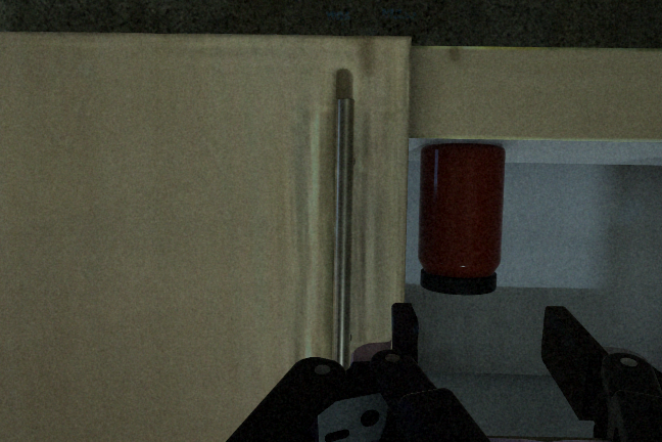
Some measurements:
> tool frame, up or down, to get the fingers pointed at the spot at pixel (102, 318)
down
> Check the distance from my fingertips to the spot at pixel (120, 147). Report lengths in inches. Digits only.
11.4
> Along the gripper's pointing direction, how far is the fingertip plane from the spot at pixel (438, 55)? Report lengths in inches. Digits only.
7.7
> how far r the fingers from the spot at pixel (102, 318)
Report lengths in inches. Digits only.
11.8
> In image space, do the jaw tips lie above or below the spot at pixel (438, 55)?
below
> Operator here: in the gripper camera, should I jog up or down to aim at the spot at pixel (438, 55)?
up
